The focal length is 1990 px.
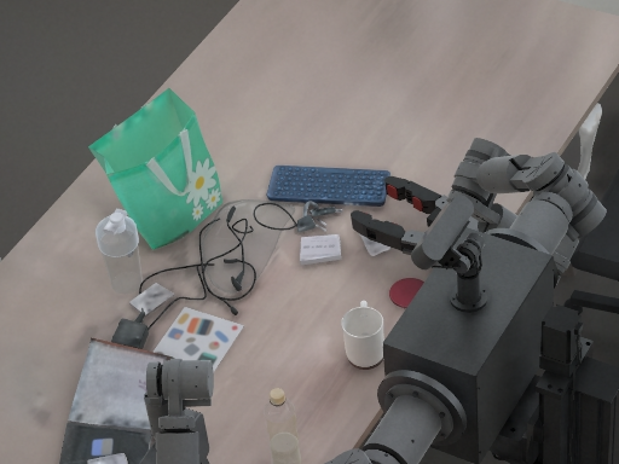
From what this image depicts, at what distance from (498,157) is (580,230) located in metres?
0.26

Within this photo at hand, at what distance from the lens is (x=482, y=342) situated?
3418 millimetres

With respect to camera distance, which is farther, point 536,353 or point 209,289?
point 209,289

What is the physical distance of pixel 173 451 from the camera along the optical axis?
10.901 ft

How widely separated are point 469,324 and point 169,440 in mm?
560

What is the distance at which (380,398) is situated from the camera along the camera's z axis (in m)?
3.48

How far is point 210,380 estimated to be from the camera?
11.016ft

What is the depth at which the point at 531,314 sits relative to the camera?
353.8 centimetres

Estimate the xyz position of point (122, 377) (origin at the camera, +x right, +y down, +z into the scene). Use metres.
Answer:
(-0.390, 0.304, 4.148)

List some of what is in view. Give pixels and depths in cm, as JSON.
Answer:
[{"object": "green tote bag", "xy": [152, 141], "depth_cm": 448.2}, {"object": "white mug", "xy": [365, 355], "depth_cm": 411.4}, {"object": "black power adapter", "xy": [126, 332], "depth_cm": 424.2}, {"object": "clear bottle", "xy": [283, 439], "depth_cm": 388.2}, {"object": "dark blue keyboard", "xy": [293, 190], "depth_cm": 453.8}]

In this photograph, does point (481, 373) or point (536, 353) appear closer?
point (481, 373)

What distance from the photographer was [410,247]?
14.144ft

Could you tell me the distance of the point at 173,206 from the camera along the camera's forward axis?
4.41 m

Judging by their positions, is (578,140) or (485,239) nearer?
(485,239)

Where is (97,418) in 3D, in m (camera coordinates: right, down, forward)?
(-0.437, 0.385, 4.095)

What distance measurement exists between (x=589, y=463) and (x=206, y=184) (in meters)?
1.28

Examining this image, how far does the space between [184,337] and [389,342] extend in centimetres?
91.7

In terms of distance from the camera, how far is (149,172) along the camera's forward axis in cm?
431.8
